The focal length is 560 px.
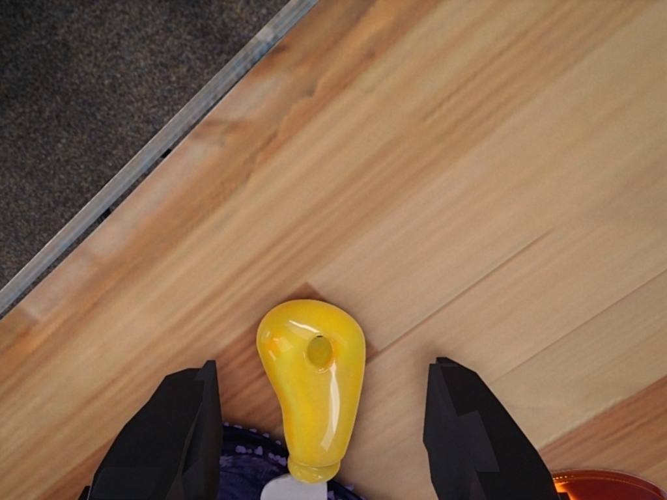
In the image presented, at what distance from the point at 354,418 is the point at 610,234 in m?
0.081

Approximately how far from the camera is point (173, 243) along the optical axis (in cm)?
14.1

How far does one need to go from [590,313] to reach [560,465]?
55mm

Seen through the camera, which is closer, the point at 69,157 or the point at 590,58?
the point at 590,58

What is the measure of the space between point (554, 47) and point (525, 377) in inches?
3.50

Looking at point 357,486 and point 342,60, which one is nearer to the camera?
point 342,60

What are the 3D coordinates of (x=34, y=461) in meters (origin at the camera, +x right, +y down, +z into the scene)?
(-0.093, 0.065, 0.172)

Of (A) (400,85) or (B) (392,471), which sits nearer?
(A) (400,85)

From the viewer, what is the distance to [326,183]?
13.4cm

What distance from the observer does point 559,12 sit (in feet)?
0.387

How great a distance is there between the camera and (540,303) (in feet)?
0.485

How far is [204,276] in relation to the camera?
0.475 feet

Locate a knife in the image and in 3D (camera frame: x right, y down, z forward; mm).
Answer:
(323, 386), at (-3, 34, 140)

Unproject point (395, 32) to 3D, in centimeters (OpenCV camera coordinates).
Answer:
(1.3, -4.7, 12.0)

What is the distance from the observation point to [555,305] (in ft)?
0.486

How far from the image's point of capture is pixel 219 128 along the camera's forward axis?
128 mm

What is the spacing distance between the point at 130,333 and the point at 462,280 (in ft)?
0.297

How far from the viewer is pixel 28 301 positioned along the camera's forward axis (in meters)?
0.148
